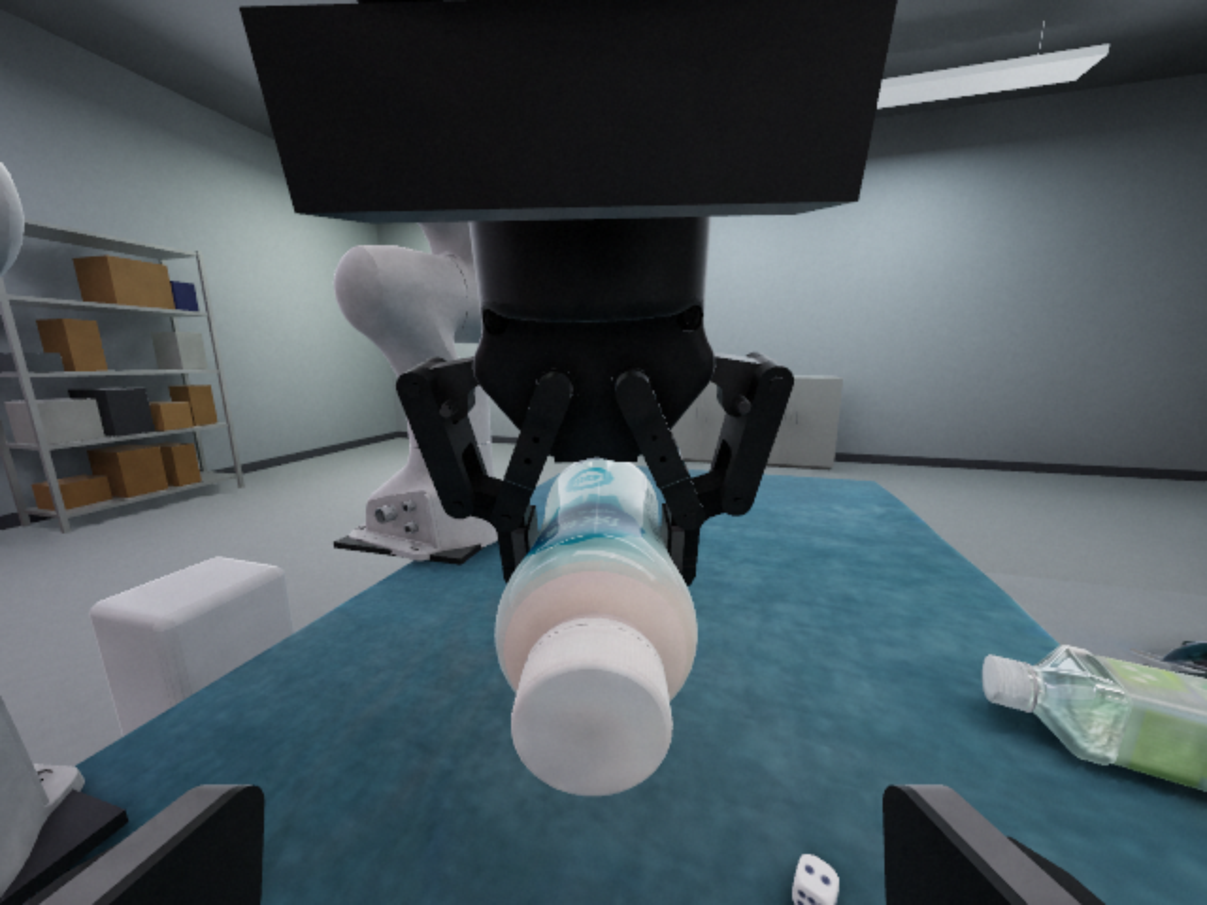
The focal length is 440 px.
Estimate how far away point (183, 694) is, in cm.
41.2
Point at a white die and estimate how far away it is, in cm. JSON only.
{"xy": [811, 890], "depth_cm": 20.2}
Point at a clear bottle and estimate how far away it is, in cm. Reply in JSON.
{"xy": [1145, 738], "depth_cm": 26.8}
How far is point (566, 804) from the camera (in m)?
0.260
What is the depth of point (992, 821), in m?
0.249
